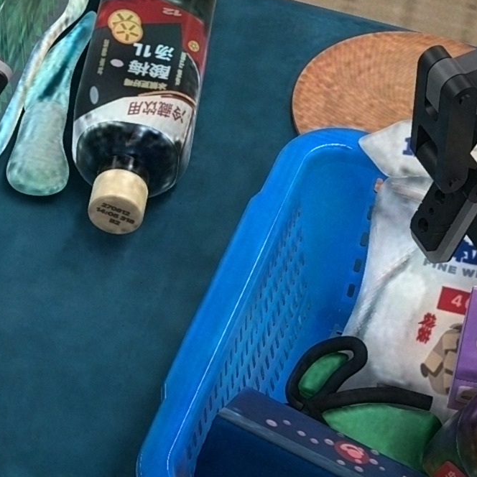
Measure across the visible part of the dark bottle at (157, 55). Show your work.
Actual size ≈ 6.8 cm
Edges: (89, 44), (206, 64)
Size in pixels = √((206 − 89)² + (64 − 44)²) = 119 px
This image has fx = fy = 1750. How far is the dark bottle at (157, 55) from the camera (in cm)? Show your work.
Distance = focal length × actual size ÷ size in pixels = 1750 × 6.8 ÷ 119 = 100.0 cm
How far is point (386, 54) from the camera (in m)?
1.108
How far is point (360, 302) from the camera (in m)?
0.888
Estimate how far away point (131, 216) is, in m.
0.946
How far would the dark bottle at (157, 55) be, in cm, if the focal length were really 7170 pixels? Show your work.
Distance = focal length × actual size ÷ size in pixels = 7170 × 6.8 ÷ 119 = 409.7 cm
